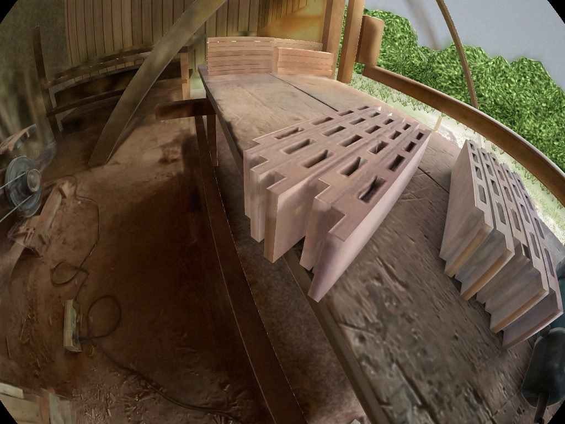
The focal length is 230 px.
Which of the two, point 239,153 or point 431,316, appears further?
point 239,153

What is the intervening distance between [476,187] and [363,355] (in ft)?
0.734

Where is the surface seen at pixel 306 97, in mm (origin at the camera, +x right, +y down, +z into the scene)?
(75, -357, 668)

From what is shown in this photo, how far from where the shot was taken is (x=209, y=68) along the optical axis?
2.847ft

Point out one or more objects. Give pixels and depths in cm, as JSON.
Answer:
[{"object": "power socket block", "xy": [72, 323], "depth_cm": 63.2}]

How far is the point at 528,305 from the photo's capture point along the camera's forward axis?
117mm

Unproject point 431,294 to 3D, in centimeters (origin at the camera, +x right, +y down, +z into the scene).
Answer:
(15.1, 8.4, 19.4)

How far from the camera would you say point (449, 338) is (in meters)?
0.156

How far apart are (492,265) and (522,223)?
0.091 metres

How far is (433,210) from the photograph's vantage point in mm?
296

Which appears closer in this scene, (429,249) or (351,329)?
(351,329)

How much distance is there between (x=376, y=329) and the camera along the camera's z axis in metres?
0.169

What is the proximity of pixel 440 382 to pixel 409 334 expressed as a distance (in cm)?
5.6

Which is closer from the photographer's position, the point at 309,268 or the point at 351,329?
the point at 351,329

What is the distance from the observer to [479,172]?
24.1 centimetres

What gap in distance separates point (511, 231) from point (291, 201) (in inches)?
9.07

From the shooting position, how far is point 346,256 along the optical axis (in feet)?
0.563

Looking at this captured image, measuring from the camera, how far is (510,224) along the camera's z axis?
0.534ft
